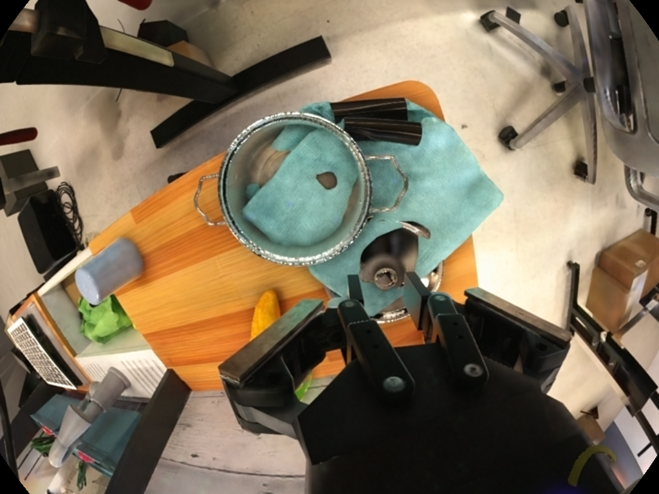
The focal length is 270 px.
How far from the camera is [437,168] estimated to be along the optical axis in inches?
6.47

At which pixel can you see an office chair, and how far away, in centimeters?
[573, 94], 44.0 centimeters

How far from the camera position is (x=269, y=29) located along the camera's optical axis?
0.586m

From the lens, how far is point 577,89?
0.428m

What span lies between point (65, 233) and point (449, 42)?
172.5cm

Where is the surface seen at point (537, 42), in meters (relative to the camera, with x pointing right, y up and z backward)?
(0.575, 0.565, -0.422)

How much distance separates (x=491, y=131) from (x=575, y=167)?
390 mm

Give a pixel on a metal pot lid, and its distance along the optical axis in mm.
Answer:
[394,251], 200 mm

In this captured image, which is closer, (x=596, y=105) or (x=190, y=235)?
(x=190, y=235)

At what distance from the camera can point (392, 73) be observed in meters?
0.625

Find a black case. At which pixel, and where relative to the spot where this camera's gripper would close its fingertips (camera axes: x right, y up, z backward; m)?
[56,245], offset (-1.293, 0.032, -0.608)

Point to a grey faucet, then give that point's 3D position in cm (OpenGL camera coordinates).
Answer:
[81,419], at (-30.2, -21.0, -17.4)

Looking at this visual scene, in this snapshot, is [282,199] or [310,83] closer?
[282,199]

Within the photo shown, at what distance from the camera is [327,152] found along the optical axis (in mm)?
168

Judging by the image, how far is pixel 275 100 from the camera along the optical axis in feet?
2.206

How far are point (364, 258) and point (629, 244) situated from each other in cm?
145.3

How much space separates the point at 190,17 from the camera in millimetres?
556

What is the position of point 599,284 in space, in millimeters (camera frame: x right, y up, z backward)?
(1218, -170, -760)

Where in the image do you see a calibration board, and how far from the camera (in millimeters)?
[60, 379], 343 millimeters

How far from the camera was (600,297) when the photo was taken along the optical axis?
2.474 feet

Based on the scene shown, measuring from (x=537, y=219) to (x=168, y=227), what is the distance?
1.037 m

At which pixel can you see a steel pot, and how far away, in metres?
[260, 166], 0.184 metres

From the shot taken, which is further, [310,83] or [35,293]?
[310,83]
